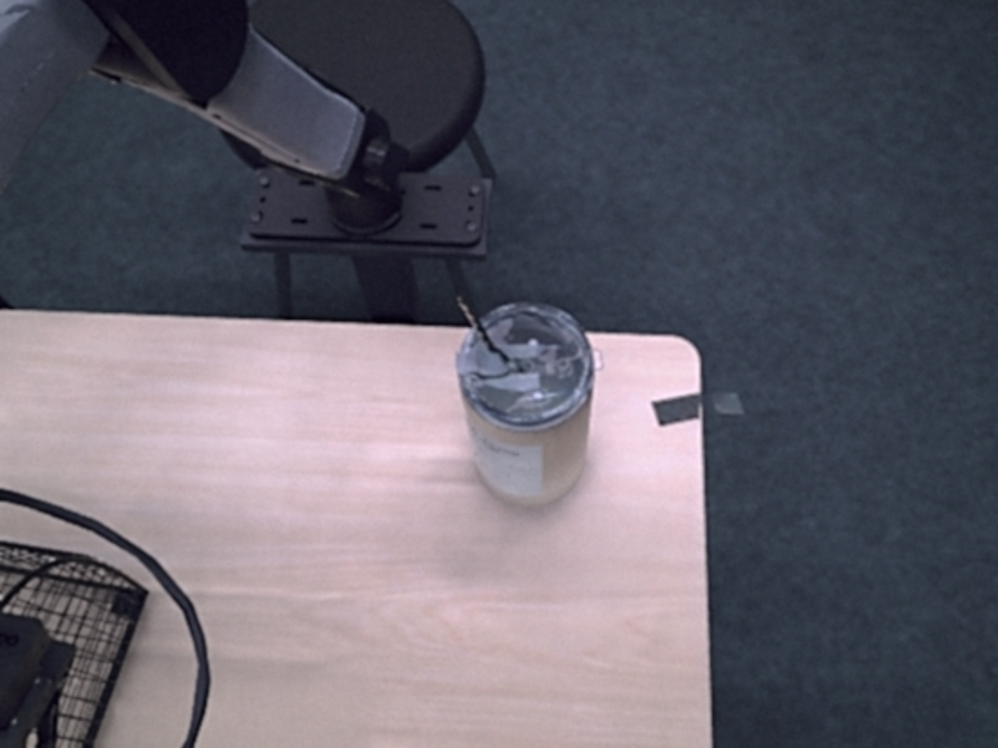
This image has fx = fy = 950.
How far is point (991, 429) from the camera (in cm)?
142.6
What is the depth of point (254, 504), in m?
0.716
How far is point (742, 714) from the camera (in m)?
1.225
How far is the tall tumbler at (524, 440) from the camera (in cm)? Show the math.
Real size ≈ 8.1 cm
Edge pixels: (470, 443), (587, 438)
Apparent size = √((587 - 470)² + (443 - 438)²) = 117 px
Depth = focal length × real size / apparent size = 950 × 8.1 / 117 = 65.8 cm
